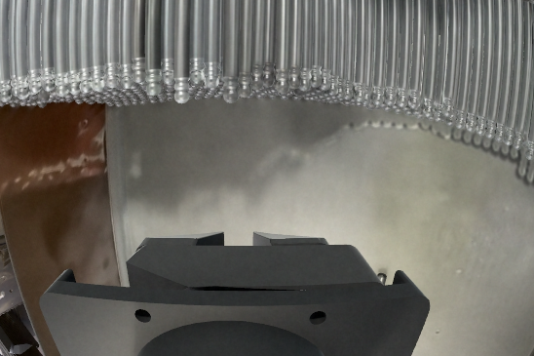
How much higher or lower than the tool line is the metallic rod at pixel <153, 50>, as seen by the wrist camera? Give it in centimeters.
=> up 11.1 cm
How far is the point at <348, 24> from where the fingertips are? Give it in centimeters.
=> 18.6 cm
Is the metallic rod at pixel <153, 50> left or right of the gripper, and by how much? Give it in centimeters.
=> left 4.9 cm
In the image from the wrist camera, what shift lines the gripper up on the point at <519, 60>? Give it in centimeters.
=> right 23.7 cm / up 14.3 cm
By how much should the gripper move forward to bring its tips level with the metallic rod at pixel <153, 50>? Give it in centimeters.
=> 1.7 cm
